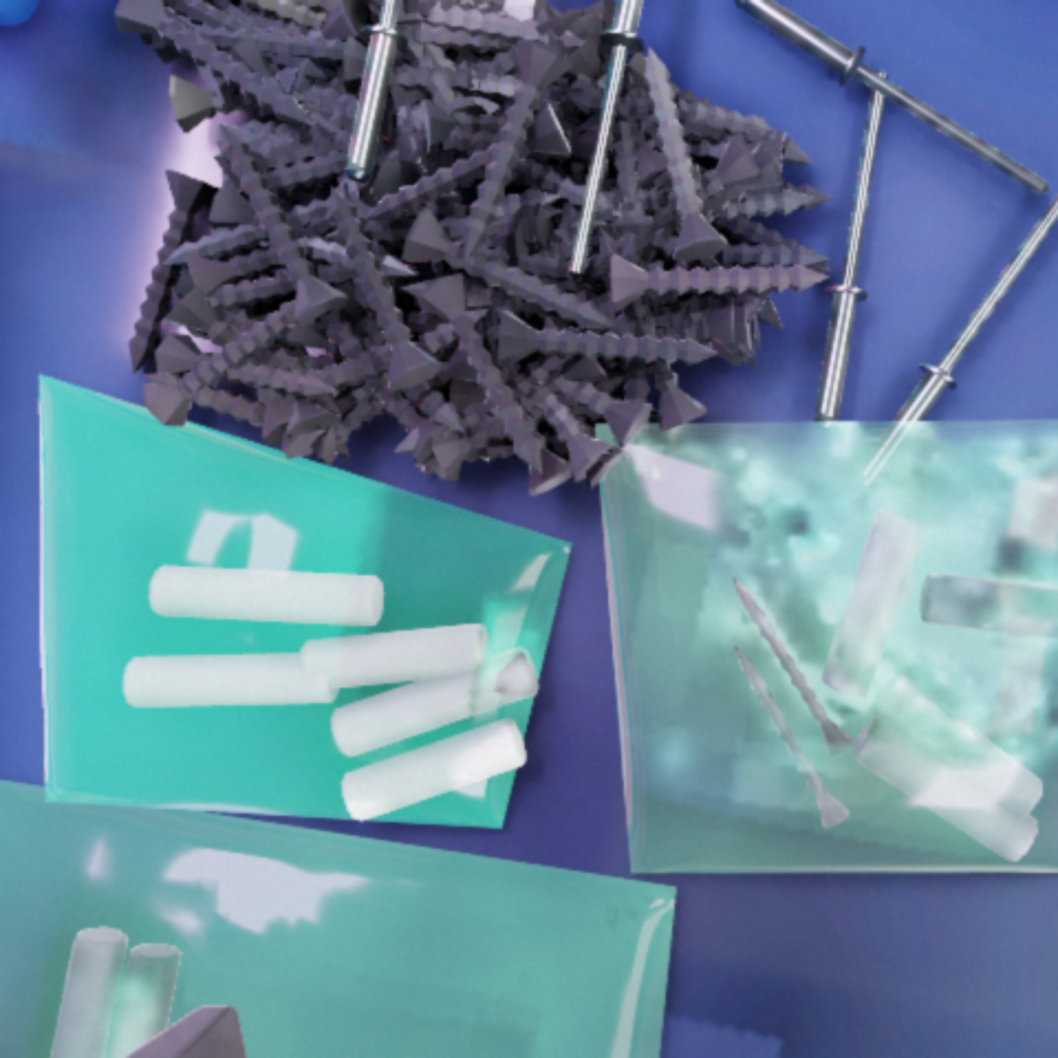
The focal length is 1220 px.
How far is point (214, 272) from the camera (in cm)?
15.5
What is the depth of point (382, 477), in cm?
16.4
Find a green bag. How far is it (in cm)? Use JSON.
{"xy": [803, 569], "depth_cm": 14.9}
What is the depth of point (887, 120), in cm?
16.4
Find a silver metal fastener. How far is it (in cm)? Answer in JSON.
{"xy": [843, 325], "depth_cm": 15.9}
